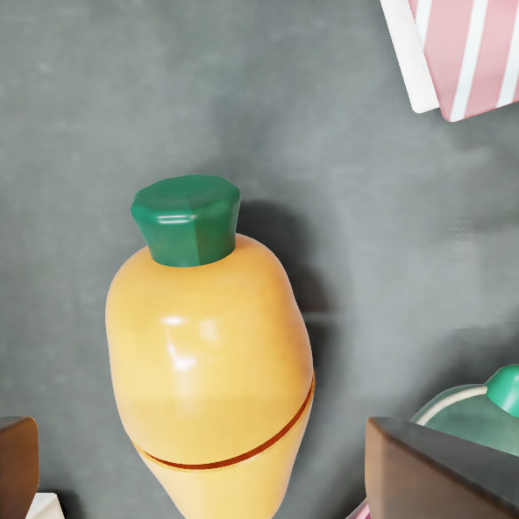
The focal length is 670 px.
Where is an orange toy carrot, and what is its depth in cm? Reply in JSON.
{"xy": [183, 386], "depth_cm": 11.4}
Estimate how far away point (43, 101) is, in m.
0.16
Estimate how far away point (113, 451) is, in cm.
17.9
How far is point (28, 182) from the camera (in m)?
0.16
